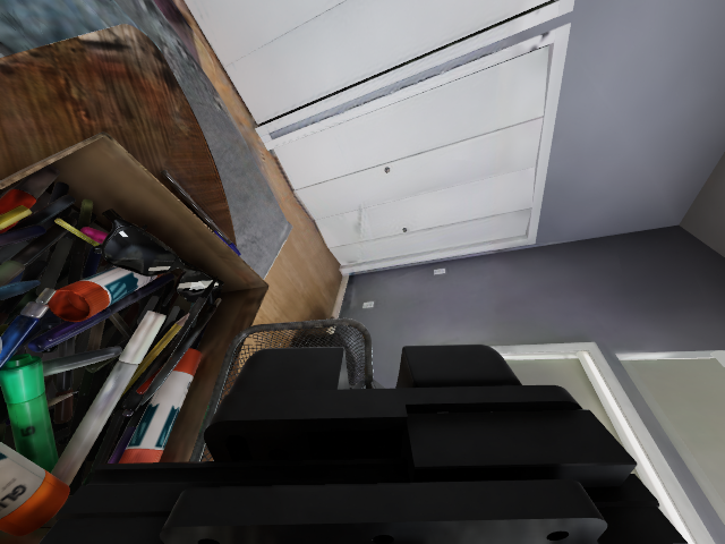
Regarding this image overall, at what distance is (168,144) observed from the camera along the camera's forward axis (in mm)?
329

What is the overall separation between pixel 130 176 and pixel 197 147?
0.20 m

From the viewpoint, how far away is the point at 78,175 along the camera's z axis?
0.685 ft

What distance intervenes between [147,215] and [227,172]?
0.95 meters

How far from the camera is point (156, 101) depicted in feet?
1.06

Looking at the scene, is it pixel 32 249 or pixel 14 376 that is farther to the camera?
pixel 32 249

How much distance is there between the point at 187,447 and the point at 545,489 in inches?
11.09

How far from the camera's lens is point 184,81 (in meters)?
0.91

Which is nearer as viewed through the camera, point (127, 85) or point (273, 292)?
point (127, 85)

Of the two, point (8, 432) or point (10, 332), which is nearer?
point (10, 332)

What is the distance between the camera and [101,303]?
191 mm

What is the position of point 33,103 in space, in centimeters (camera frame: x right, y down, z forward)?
(-29.4, -15.0, 22.2)

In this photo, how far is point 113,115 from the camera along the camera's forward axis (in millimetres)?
277

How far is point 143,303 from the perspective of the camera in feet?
0.85

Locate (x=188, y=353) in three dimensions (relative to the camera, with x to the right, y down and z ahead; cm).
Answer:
(-17.9, 8.3, 25.5)

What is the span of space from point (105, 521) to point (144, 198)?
0.27 metres

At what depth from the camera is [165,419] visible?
21.9cm
